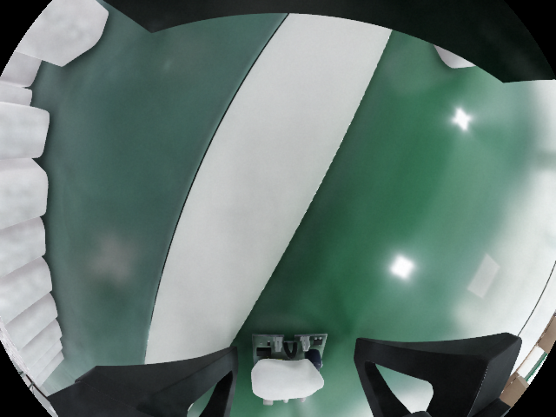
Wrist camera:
How far away from the viewer does the circuit board near column 295, row 373 sit? Use centimetres. Roughly is fine. Tell me briefly.
Roughly 7 cm from the viewpoint.
Estimate the camera's range to the spot at pixel column 419, row 122. Use centimetres. Roughly is fine. Answer in a sentence.
That's 7 cm.
How far is the spot at pixel column 247, row 223 from where the picture was taken? Use centimetres. Roughly is fine. Answer in a sentence.
That's 8 cm.
